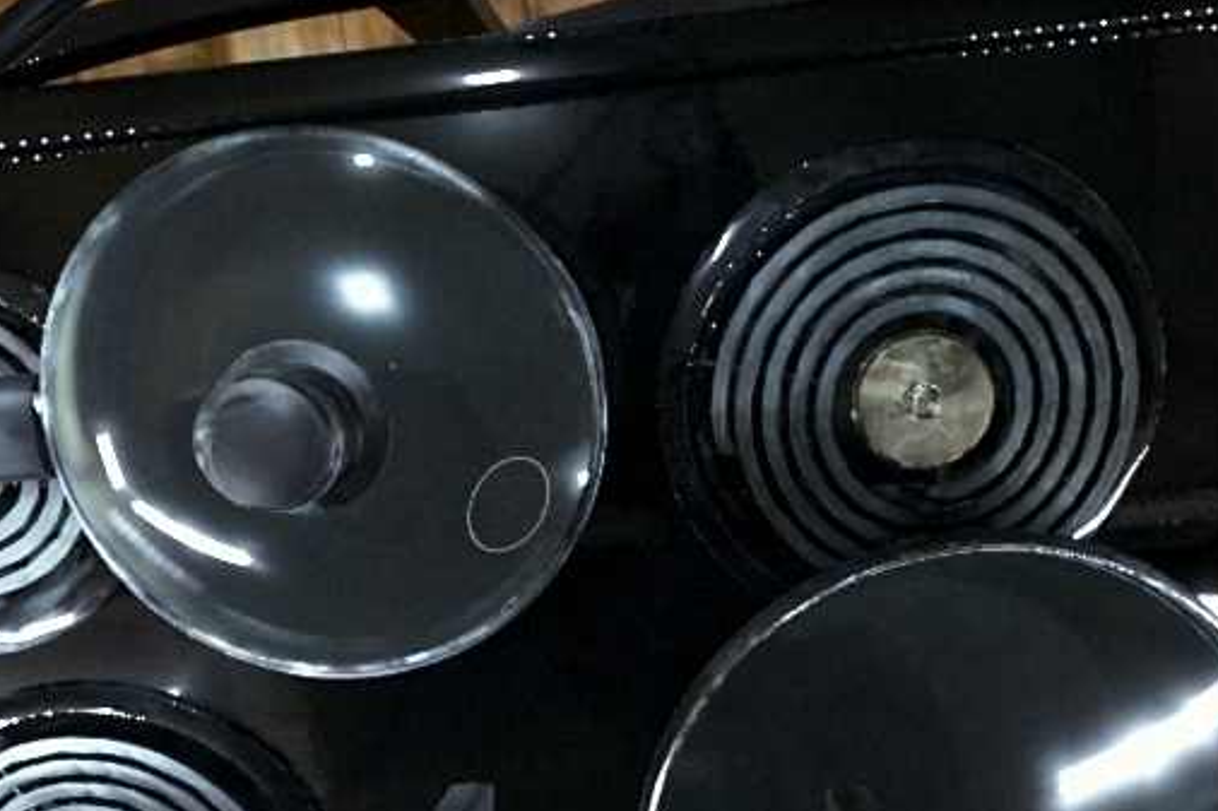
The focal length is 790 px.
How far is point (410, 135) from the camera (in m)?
0.339
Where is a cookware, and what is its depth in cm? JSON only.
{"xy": [374, 306], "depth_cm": 25.0}
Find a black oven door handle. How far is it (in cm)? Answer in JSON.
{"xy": [133, 37], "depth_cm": 39.0}
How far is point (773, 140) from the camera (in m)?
0.341
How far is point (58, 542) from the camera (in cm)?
35.7
